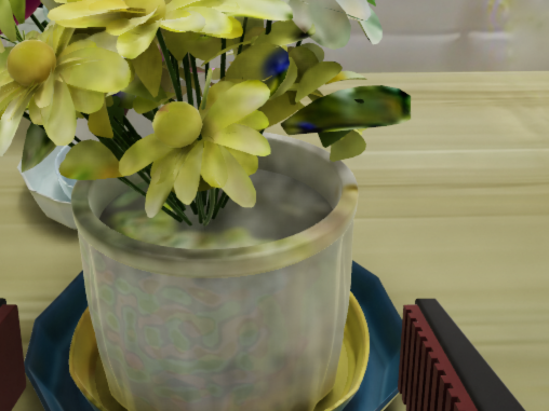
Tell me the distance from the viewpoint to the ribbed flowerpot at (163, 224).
0.20 metres from the camera.
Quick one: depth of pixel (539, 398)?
I'd say 0.23 metres.
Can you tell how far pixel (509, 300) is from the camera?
0.28 metres, roughly.
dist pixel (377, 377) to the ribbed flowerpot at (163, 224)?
Looks like 0.10 metres.
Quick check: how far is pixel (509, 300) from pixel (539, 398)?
About 0.06 metres.
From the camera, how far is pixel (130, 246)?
Depth: 0.16 metres.
